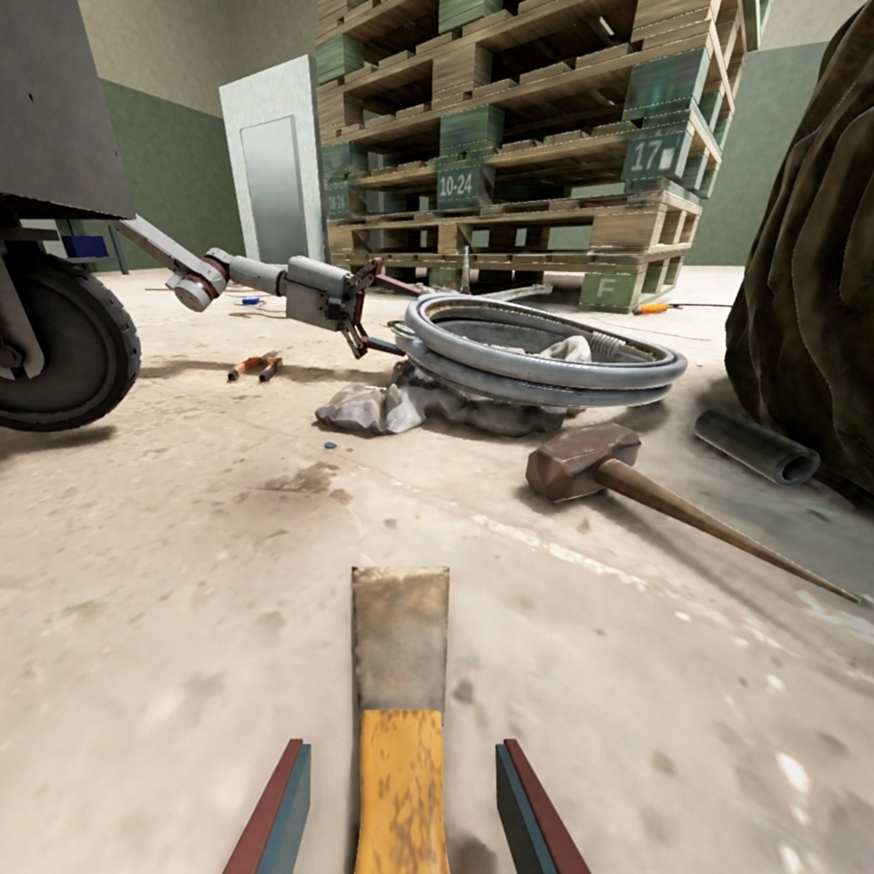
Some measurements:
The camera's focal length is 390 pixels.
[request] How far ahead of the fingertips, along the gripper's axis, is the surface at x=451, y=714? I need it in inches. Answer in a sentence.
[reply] In the pointing direction, the distance still to close between the jaws and the surface at x=451, y=714 is 1.4 inches.
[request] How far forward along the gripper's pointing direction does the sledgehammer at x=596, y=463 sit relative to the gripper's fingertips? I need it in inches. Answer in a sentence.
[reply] The axial distance from the jaws to the sledgehammer at x=596, y=463 is 5.8 inches.
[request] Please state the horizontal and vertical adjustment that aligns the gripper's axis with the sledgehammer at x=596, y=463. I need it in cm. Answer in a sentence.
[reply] The alignment correction needed for the sledgehammer at x=596, y=463 in the tool frame is 14.7 centimetres right and 10.4 centimetres up.
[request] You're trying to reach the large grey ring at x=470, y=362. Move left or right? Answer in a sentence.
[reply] Horizontally, the large grey ring at x=470, y=362 is offset from the gripper to the right.
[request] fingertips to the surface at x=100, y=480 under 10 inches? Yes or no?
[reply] no
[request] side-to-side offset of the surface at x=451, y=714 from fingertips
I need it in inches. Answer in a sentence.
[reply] Measured sideways from the fingers, the position of the surface at x=451, y=714 is 0.8 inches right.
